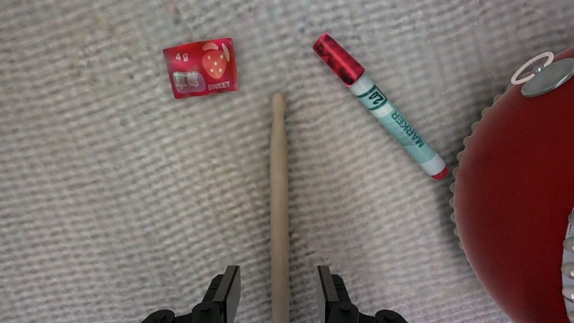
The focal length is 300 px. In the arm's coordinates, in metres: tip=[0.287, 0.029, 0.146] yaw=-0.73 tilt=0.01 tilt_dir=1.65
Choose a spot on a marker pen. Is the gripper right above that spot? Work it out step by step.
Marker pen: at (359, 86)
Spot straight below the gripper: (281, 234)
Gap right in the picture ≈ 0.061 m
Gap up in the picture ≈ 0.121 m
Picture right, in the arm's axes = (cos(yaw), sin(yaw)) = (cos(-0.73), sin(-0.73)) = (0.745, -0.667)
Picture up, in the arm's axes = (-sin(yaw), cos(yaw)) = (0.667, 0.745)
Move = gap right × picture right + gap up × picture up = 0.061 × (0.745, -0.667) + 0.121 × (0.667, 0.745) = (0.126, 0.049) m
Target = tip + move = (0.287, 0.029) + (0.126, 0.049) = (0.413, 0.078) m
Length of the move = √(0.126² + 0.049²) = 0.135 m
Lined up (within 0.02 m)? 0.135 ≥ 0.02, so no
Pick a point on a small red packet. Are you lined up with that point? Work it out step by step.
Small red packet: at (202, 73)
Spot straight below the gripper: (281, 234)
Gap right in the picture ≈ -0.063 m
Gap up in the picture ≈ 0.132 m
Picture right, in the arm's axes = (cos(yaw), sin(yaw)) = (cos(-0.73), sin(-0.73)) = (0.745, -0.667)
Picture up, in the arm's axes = (-sin(yaw), cos(yaw)) = (0.667, 0.745)
Move = gap right × picture right + gap up × picture up = -0.063 × (0.745, -0.667) + 0.132 × (0.667, 0.745) = (0.041, 0.140) m
Target = tip + move = (0.287, 0.029) + (0.041, 0.140) = (0.328, 0.169) m
Length of the move = √(0.041² + 0.140²) = 0.146 m
Lined up (within 0.02 m)? 0.146 ≥ 0.02, so no
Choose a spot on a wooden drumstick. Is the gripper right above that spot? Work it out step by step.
Wooden drumstick: at (279, 100)
Spot straight below the gripper: (281, 234)
Gap right in the picture ≈ -0.002 m
Gap up in the picture ≈ 0.110 m
Picture right, in the arm's axes = (cos(yaw), sin(yaw)) = (cos(-0.73), sin(-0.73)) = (0.745, -0.667)
Picture up, in the arm's axes = (-sin(yaw), cos(yaw)) = (0.667, 0.745)
Move = gap right × picture right + gap up × picture up = -0.002 × (0.745, -0.667) + 0.110 × (0.667, 0.745) = (0.072, 0.083) m
Target = tip + move = (0.287, 0.029) + (0.072, 0.083) = (0.359, 0.112) m
Length of the move = √(0.072² + 0.083²) = 0.110 m
Lined up (within 0.02 m)? 0.110 ≥ 0.02, so no
